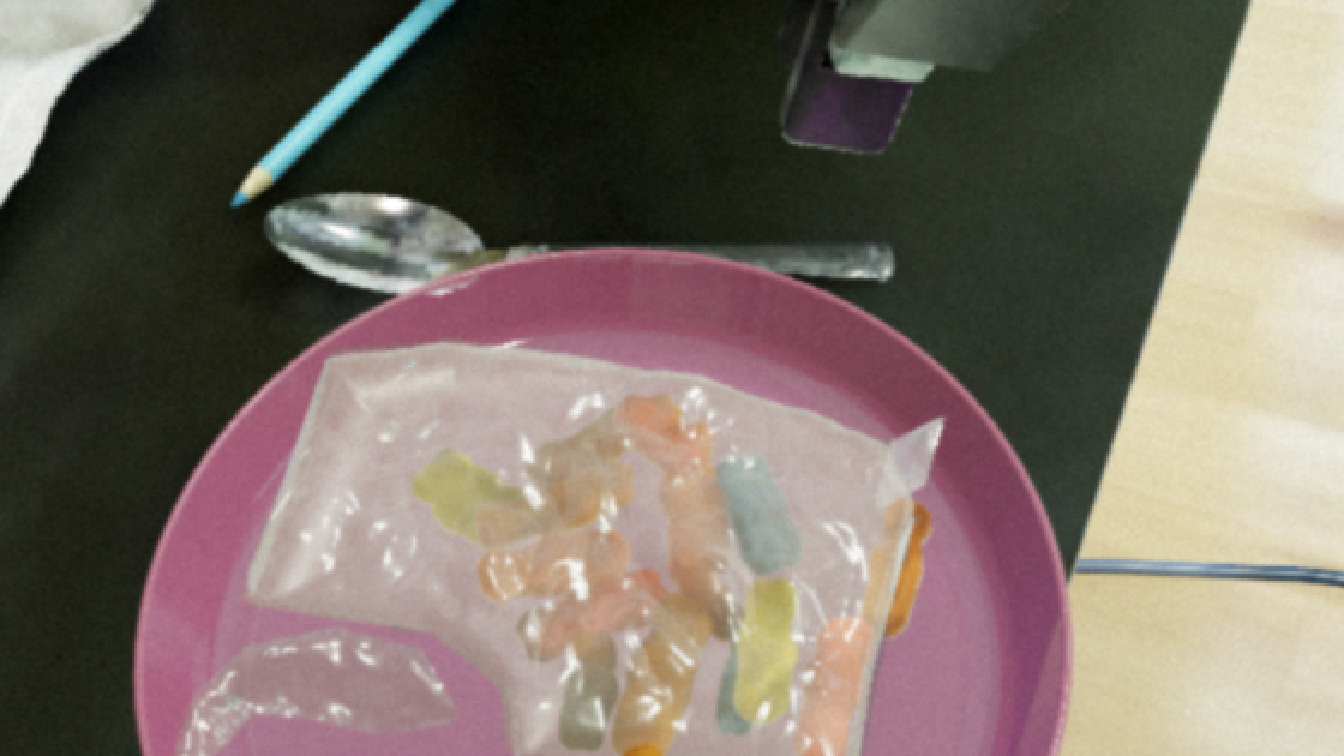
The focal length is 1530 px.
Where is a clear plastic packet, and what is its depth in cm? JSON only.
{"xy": [735, 510], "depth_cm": 31.8}
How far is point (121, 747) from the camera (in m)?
0.33
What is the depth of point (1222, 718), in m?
1.04
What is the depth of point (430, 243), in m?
0.41
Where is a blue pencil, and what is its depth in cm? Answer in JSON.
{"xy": [334, 106], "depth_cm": 45.3}
